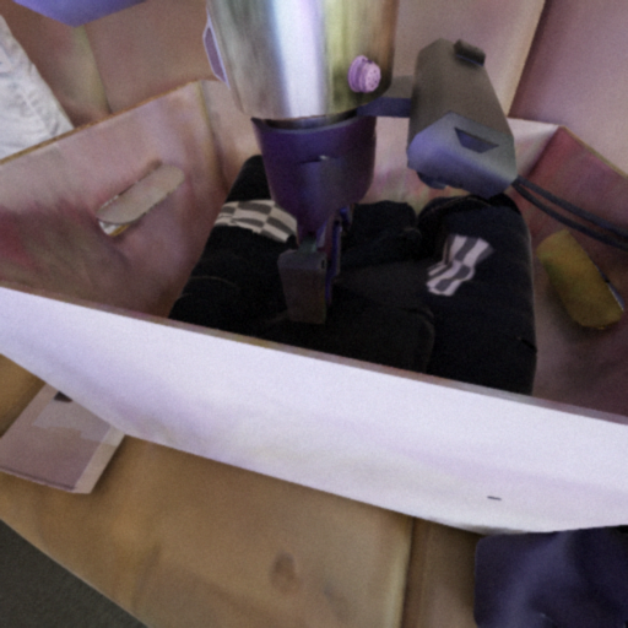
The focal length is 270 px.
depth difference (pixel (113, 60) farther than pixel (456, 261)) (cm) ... 16
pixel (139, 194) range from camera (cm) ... 23
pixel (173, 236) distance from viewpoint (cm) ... 31
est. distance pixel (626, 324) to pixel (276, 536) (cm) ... 35
